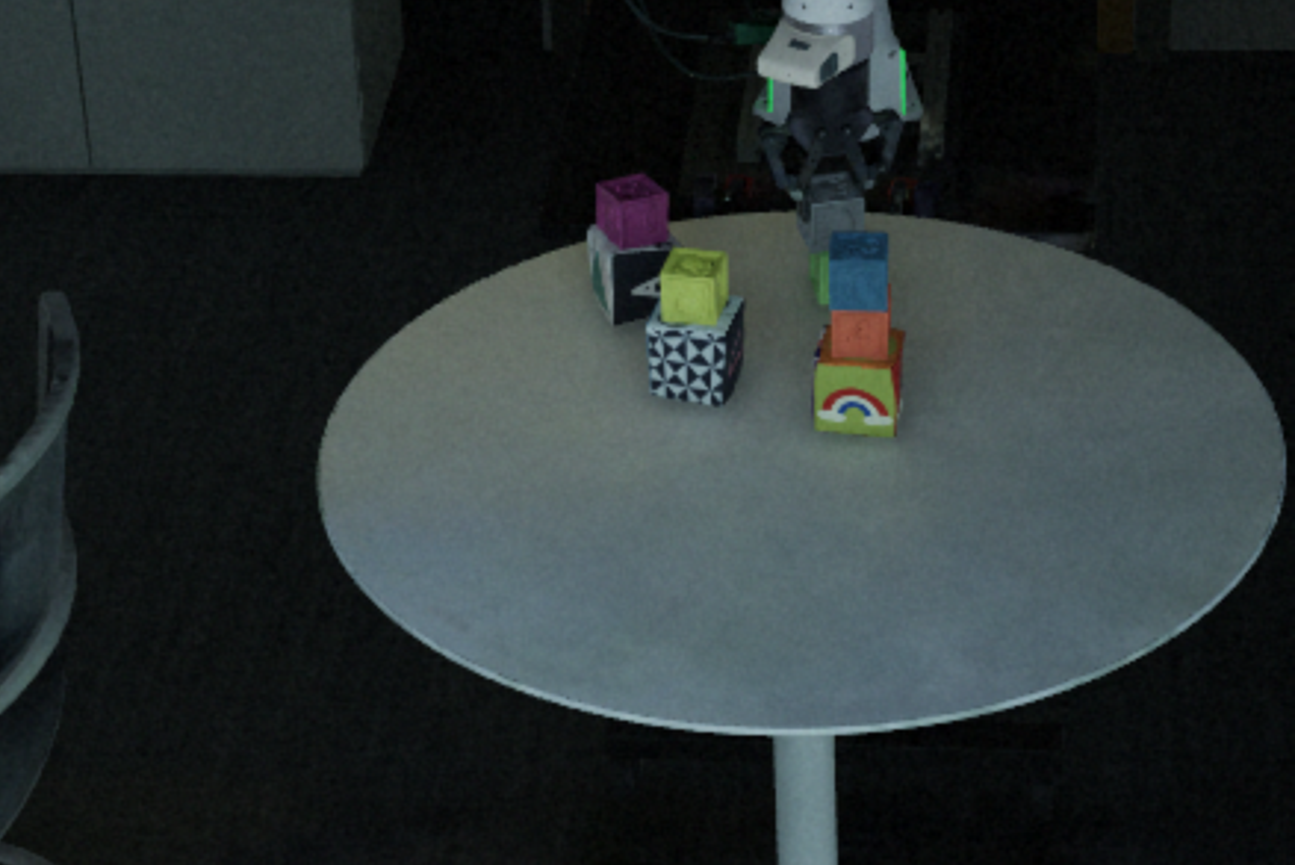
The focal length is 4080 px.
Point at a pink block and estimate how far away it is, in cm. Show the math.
Location: (629, 199)
Opposite edges: (632, 174), (632, 247)
Apparent span = 247 − 174 = 73 px
Physical span ≈ 7.6 cm
Depth = focal length × physical span ÷ apparent span = 4080 × 7.6 ÷ 73 = 424.8 cm
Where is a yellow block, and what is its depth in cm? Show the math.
Location: (682, 302)
Opposite edges: (694, 247), (694, 324)
Apparent span = 324 − 247 = 77 px
Physical span ≈ 7.4 cm
Depth = focal length × physical span ÷ apparent span = 4080 × 7.4 ÷ 77 = 392.1 cm
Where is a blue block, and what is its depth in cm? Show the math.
Location: (862, 261)
Opposite edges: (858, 230), (858, 309)
Apparent span = 309 − 230 = 79 px
Physical span ≈ 7.6 cm
Depth = focal length × physical span ÷ apparent span = 4080 × 7.6 ÷ 79 = 392.5 cm
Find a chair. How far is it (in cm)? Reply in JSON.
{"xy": [13, 683], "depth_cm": 415.5}
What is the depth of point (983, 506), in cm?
377.7
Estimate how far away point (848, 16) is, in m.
3.82
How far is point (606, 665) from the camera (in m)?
3.59
